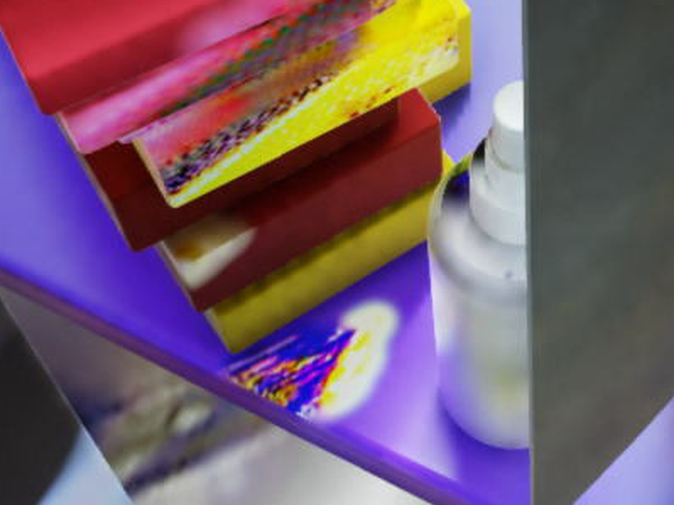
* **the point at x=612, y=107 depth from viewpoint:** 10.7 in
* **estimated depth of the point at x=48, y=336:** 19.6 in
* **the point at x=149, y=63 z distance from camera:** 13.7 in
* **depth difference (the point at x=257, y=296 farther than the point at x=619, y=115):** 7.6 in
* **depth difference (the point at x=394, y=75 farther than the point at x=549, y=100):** 6.2 in
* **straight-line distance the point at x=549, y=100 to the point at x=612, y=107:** 0.8 in
